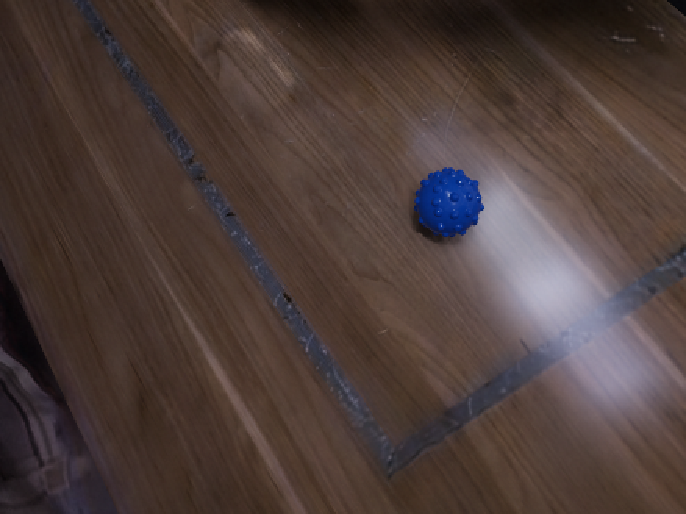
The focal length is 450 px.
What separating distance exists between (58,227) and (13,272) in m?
0.080

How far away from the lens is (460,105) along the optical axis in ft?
1.467

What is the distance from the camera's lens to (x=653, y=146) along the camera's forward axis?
1.303 feet

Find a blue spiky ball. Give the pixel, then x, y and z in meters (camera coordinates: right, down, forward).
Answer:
(447, 189), at (0.089, -0.057, 0.381)

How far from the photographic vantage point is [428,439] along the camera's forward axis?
40.9cm

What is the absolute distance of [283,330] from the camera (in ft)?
1.507

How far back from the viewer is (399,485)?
0.410 metres

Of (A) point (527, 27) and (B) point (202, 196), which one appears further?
(B) point (202, 196)

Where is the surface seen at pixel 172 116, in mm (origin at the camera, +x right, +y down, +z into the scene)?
(-199, -165, 532)

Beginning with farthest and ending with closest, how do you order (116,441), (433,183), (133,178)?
(133,178) → (116,441) → (433,183)

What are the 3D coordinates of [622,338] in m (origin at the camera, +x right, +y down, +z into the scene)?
(0.239, 0.069, 0.382)

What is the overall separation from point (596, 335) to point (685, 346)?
0.067m

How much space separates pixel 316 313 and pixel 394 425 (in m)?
0.129

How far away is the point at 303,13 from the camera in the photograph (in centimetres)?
50.8

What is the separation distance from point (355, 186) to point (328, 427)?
0.238 metres

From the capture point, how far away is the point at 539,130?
424 mm

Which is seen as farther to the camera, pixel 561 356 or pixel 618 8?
pixel 618 8

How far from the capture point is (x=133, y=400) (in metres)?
0.490
